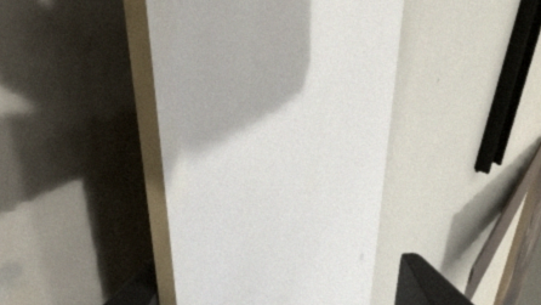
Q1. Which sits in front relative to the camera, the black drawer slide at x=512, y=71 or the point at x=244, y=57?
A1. point at x=244, y=57

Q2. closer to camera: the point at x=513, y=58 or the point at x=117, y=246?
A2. point at x=117, y=246

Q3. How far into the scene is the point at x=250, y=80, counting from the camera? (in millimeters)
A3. 102

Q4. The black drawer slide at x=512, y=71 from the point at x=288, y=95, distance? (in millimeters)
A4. 235

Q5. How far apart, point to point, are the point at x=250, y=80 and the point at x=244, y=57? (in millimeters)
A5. 5

